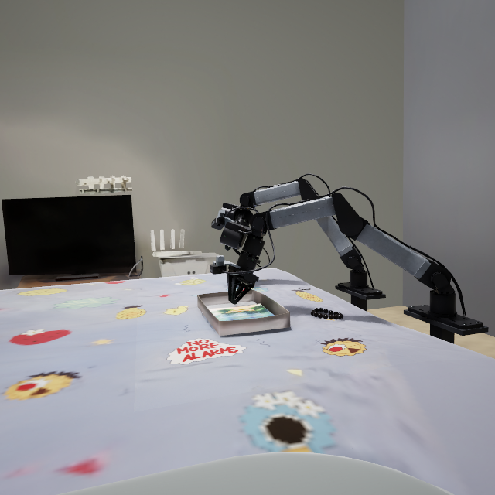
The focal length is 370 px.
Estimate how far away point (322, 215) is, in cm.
103.8
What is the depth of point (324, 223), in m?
1.384
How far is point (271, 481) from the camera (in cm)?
18.0
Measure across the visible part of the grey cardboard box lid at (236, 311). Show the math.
Real span ≈ 21.8 cm
Endpoints: (204, 315), (283, 307)
Span in pixels = √((283 - 204)² + (315 - 307)²) = 79 px
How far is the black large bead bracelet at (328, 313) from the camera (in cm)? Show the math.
Real span ≈ 8.7 cm
Endpoints: (310, 311), (343, 316)
Span in pixels = √((343 - 310)² + (316 - 311)²) = 33 px
Distance from the camera = focal length × real span / span in pixels = 370 × 8.7 / 33 = 97.5 cm
